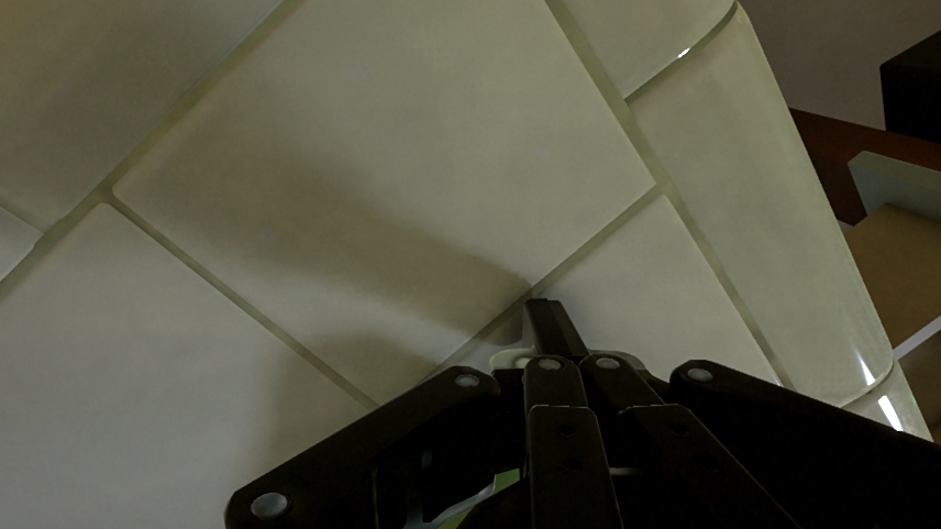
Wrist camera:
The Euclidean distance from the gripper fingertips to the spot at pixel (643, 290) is 3 centimeters.
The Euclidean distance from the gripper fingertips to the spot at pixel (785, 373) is 10 centimeters.
